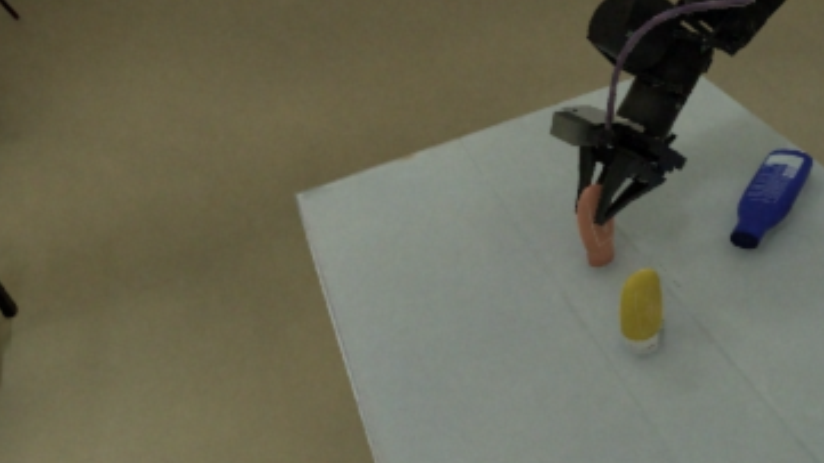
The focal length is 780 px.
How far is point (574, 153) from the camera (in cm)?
103.6
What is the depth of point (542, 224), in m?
0.943
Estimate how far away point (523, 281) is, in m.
0.876
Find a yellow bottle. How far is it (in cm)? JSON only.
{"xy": [642, 338], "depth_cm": 74.8}
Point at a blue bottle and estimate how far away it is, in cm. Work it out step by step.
Position in the image: (761, 192)
Opposite edges: (749, 187), (789, 209)
Apparent size = sqrt((789 - 749)^2 + (209 - 187)^2) = 46 px
True size: about 4.9 cm
Depth = focal length * true size / apparent size = 780 * 4.9 / 46 = 83.1 cm
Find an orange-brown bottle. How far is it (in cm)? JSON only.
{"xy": [590, 231], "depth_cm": 82.8}
